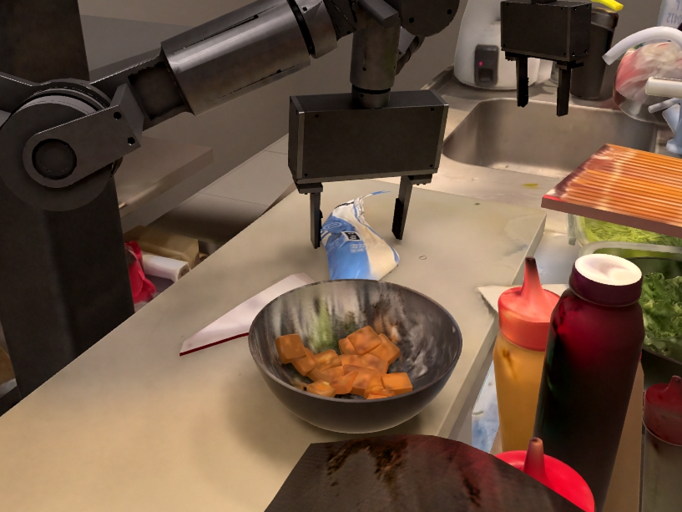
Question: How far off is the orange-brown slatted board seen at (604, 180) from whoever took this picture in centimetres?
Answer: 46.5 cm

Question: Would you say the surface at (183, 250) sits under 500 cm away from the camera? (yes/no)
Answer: yes

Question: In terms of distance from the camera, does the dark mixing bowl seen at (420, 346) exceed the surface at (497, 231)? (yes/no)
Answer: no

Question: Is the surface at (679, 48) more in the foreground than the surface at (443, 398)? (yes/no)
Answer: no

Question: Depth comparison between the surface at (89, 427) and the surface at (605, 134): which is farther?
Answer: the surface at (605, 134)

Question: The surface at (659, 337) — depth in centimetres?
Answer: 54.9 cm

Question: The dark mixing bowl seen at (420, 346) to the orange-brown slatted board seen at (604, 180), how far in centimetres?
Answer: 23.4 cm

